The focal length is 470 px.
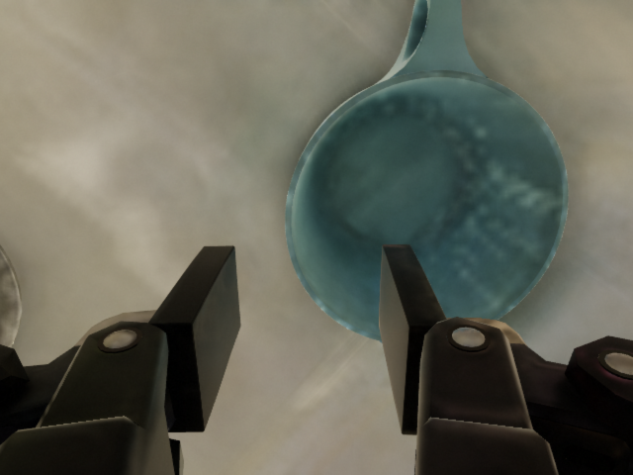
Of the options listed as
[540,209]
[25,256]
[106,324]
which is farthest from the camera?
[25,256]

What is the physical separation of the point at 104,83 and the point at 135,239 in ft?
0.228

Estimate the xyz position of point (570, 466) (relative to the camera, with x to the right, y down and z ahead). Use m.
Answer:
(0.033, 0.029, 0.060)

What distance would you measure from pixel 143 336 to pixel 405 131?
166 mm

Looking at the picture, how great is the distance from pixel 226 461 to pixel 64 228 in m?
0.152

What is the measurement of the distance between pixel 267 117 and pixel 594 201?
0.140m

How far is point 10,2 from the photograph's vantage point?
0.605 ft

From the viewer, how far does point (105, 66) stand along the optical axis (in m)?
0.195

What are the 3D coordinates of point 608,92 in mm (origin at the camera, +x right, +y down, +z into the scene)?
(103, -51, 164)

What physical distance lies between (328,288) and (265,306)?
2.52 inches

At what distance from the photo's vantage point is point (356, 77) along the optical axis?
20.3 cm

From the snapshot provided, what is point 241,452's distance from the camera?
26.5 centimetres

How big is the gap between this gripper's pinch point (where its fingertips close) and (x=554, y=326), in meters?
0.115

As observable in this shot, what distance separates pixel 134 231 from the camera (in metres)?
0.222

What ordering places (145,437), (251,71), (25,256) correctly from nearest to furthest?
1. (145,437)
2. (251,71)
3. (25,256)

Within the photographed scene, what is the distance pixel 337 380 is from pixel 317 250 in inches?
3.45

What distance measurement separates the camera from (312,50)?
0.197 metres

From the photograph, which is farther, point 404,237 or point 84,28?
point 404,237

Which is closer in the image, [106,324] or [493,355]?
[493,355]

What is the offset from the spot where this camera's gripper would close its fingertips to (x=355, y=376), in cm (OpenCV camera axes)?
(2.2, 6.1, 13.2)

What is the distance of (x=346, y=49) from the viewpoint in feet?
0.650

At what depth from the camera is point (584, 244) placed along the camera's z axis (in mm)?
188

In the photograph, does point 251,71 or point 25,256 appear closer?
point 251,71

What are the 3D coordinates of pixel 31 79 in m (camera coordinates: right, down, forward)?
(-0.115, -0.064, 0.195)

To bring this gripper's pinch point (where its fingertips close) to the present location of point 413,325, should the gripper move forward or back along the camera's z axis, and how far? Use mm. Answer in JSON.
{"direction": "back", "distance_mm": 40}

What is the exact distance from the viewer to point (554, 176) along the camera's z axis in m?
0.163

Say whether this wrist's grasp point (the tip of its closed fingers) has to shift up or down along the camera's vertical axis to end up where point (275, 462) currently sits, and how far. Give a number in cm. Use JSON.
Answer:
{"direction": "down", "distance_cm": 11.2}
